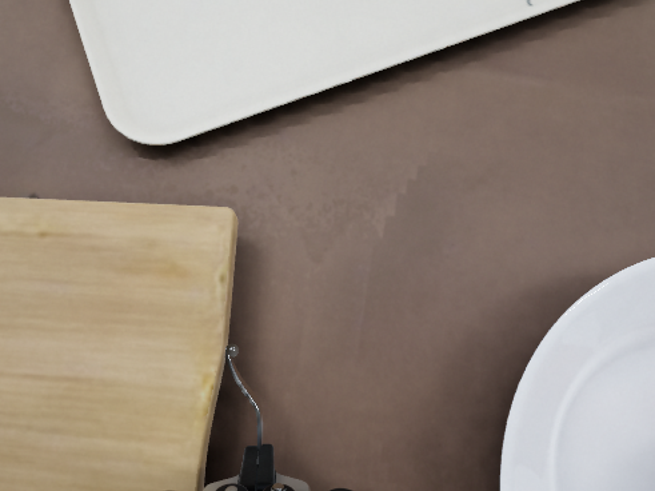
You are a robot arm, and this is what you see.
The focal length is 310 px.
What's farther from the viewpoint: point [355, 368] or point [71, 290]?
point [355, 368]
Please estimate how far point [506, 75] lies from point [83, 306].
roughly 27.3 cm
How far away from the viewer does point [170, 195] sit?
roughly 17.3 cm
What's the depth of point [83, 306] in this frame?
roughly 12.5 cm
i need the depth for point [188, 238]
roughly 14.0 cm
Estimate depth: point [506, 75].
roughly 22.7 cm
